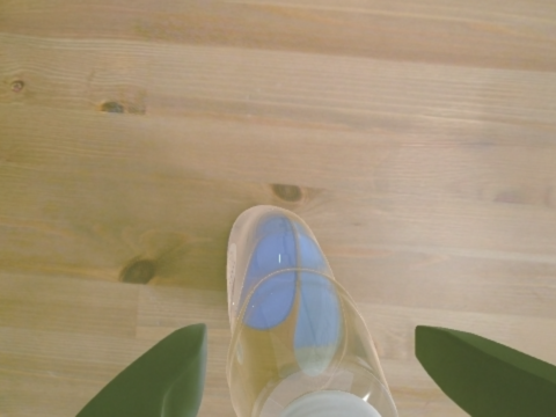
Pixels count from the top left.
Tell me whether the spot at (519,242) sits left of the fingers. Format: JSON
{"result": false}
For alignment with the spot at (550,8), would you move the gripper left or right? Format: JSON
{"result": "right"}
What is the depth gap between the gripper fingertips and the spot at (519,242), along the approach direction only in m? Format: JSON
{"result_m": 0.166}
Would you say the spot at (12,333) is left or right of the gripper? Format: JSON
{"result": "left"}
